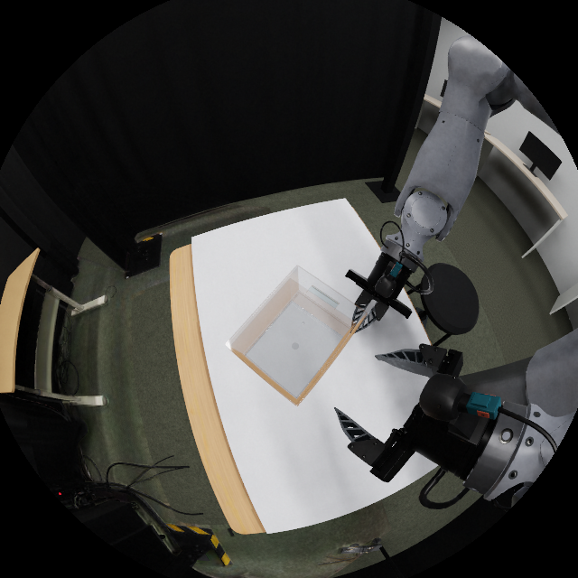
I'm trying to figure out how much farther back pixel (208,145) is than pixel (242,56). Any idea?
46.3 cm.
From where the camera stands, is pixel (432,259) or the clear plastic box at (312,340) closer?
The clear plastic box at (312,340).
Tell me the distance between the camera and pixel (92,221).
100.4 cm.
How far is pixel (92,221) located from the clear plastic box at (312,340)?
165.3 cm.
